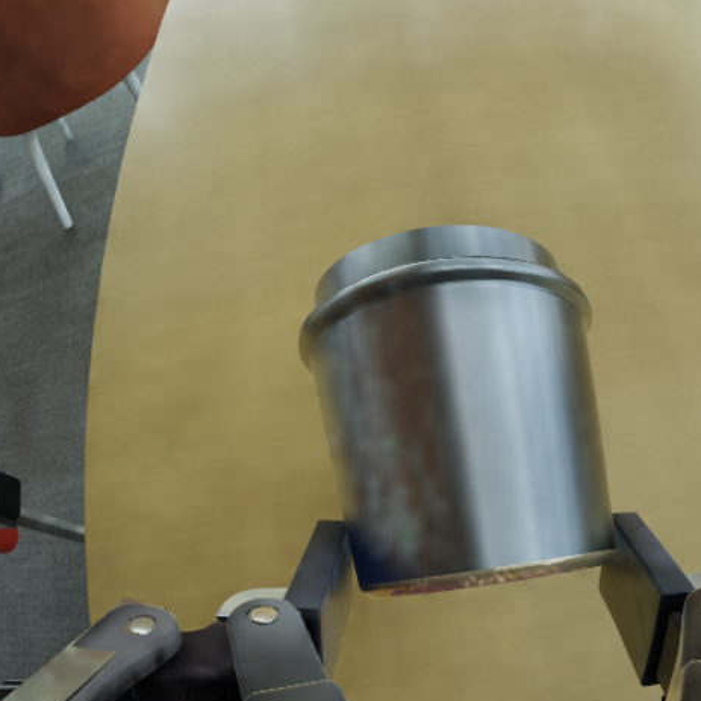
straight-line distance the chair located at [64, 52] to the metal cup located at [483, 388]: 117.9 centimeters.
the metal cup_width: 5.9 centimeters.
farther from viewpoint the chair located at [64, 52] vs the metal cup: The chair.
